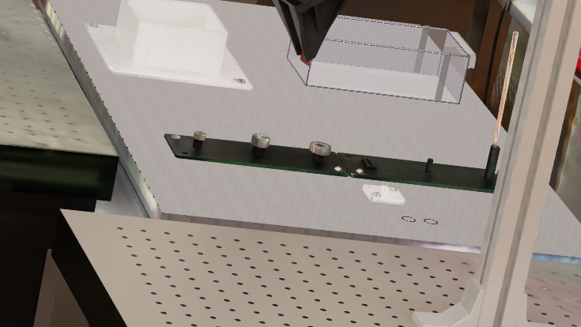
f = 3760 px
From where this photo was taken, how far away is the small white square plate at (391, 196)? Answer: Depth: 409 cm.
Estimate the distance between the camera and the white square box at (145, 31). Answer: 435 cm.
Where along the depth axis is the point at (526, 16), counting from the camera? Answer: That's 512 cm.
